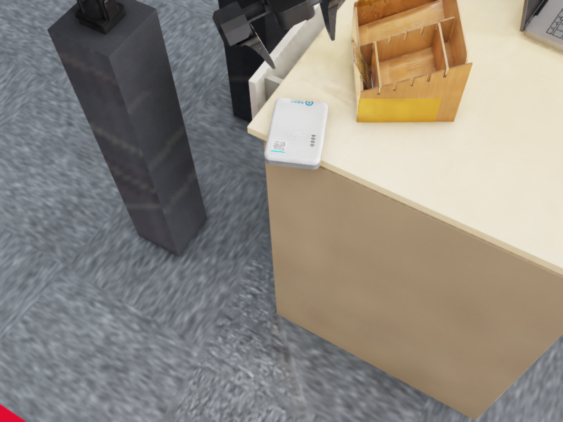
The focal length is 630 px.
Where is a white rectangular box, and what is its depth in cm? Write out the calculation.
Position in the image: (291, 138)
Edge pixels: (268, 129), (324, 137)
Span in pixels = √((324 - 268)² + (137 - 129)²) = 57 px
Physical span ≈ 8.7 cm
Distance = focal length × physical span / span in pixels = 630 × 8.7 / 57 = 96.2 cm
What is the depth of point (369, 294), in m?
1.250
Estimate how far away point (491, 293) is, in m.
1.008
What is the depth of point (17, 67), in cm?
211.9
